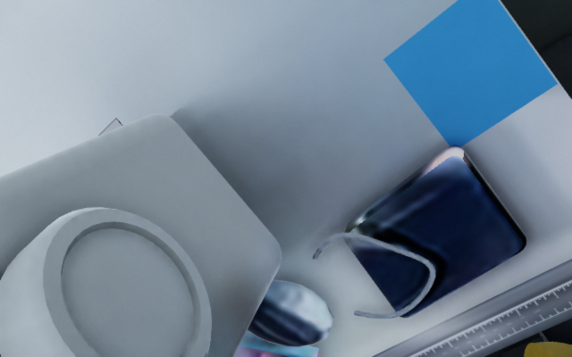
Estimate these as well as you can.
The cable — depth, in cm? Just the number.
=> 30.5
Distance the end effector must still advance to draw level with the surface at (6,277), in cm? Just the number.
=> 6.8
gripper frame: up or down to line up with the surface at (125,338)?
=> down
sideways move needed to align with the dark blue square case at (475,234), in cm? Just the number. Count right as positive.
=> 12.9
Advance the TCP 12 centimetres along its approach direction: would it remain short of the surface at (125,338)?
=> nope
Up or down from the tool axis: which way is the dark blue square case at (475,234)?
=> down
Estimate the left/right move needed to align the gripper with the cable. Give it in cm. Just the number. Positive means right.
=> 10.5
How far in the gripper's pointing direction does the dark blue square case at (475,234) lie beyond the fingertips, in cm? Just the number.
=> 18.1
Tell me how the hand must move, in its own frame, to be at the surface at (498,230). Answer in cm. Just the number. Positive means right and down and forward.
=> 14.2, 7.7, 17.8
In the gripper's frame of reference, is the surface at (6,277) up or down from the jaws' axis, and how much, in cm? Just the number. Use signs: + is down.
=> 2.3
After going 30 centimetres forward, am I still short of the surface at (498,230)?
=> nope
